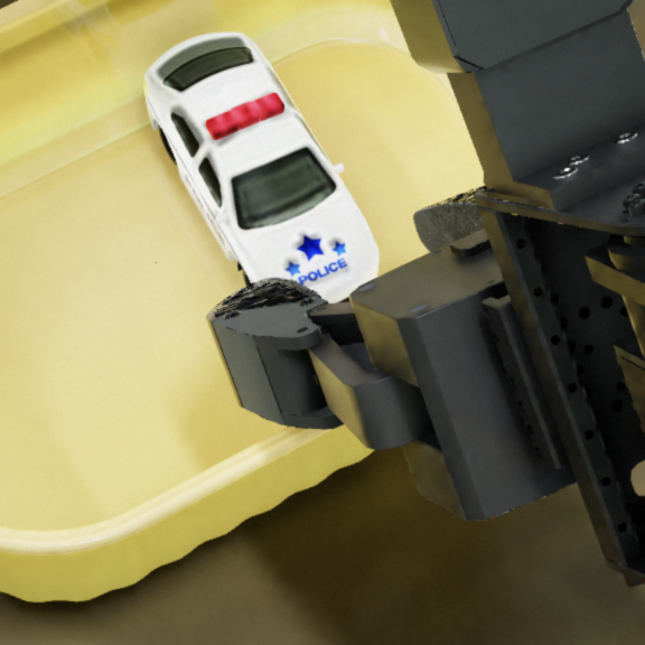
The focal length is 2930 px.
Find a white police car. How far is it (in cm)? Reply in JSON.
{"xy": [273, 207], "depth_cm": 88.0}
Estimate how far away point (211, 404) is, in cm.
87.7
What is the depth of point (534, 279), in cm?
65.9
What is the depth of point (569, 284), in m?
0.672
